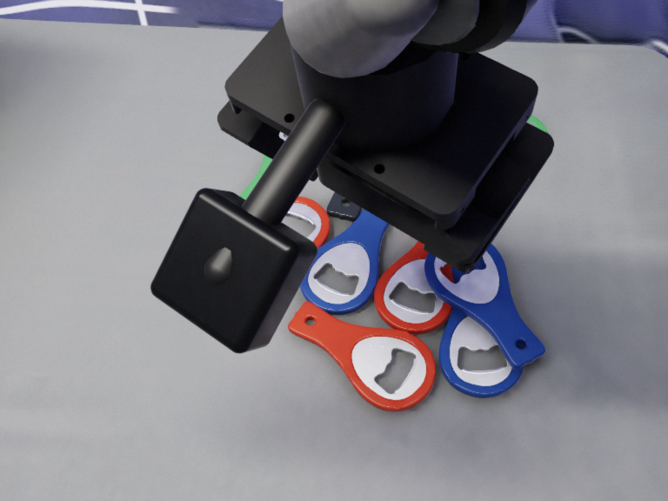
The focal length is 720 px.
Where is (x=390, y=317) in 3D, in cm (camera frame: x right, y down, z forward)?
(3.5, 4.1, 44.2)

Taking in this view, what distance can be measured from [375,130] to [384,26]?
87 mm

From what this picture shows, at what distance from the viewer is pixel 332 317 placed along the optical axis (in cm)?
44.6

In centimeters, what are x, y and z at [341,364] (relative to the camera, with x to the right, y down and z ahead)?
(0.4, 6.7, 43.0)

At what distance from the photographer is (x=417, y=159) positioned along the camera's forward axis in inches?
10.06

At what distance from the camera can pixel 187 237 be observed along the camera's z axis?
238 mm

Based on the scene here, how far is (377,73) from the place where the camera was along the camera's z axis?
21.7 centimetres

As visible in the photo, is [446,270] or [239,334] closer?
[239,334]

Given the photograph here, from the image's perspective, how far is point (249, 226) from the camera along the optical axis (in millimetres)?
231

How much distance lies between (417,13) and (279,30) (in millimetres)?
137

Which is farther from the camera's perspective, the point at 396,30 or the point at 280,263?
the point at 280,263

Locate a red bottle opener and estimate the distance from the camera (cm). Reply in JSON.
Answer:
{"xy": [357, 344], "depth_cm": 43.6}

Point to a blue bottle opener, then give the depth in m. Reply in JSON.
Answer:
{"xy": [488, 290], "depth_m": 0.441}

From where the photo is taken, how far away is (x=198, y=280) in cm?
23.7

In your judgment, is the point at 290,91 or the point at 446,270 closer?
the point at 290,91

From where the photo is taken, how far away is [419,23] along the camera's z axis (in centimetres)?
16.0

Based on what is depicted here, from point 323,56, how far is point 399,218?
0.09 metres

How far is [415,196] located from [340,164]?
3.1cm

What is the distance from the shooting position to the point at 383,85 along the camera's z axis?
222mm
